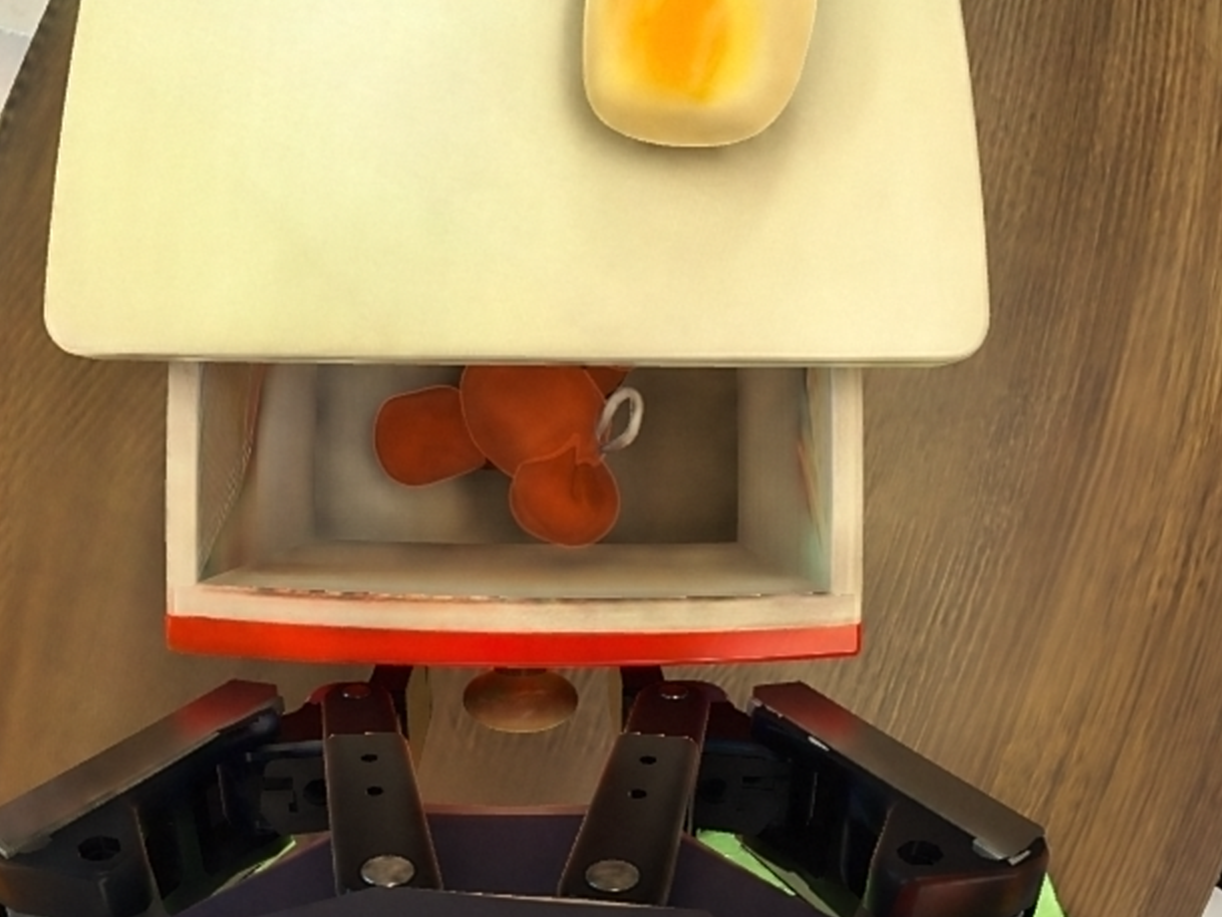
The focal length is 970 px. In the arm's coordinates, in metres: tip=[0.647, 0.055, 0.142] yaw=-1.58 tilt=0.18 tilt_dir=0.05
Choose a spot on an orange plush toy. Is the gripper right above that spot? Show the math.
Orange plush toy: at (414, 438)
Where the gripper would land: (529, 619)
Offset right in the picture ≈ -0.024 m
Offset up in the picture ≈ 0.048 m
Picture right, in the arm's axes = (cos(yaw), sin(yaw)) = (cos(-1.58), sin(-1.58)) = (-0.009, -1.000)
Picture up, in the arm's axes = (-sin(yaw), cos(yaw)) = (1.000, -0.009)
Move = offset right × picture right + offset up × picture up = -0.024 × (-0.009, -1.000) + 0.048 × (1.000, -0.009) = (0.048, 0.024) m
Target = tip + move = (0.647, 0.055) + (0.048, 0.024) = (0.695, 0.079) m
Length of the move = √(0.048² + 0.024²) = 0.054 m
Lined up (within 0.02 m)? 0.054 ≥ 0.02, so no
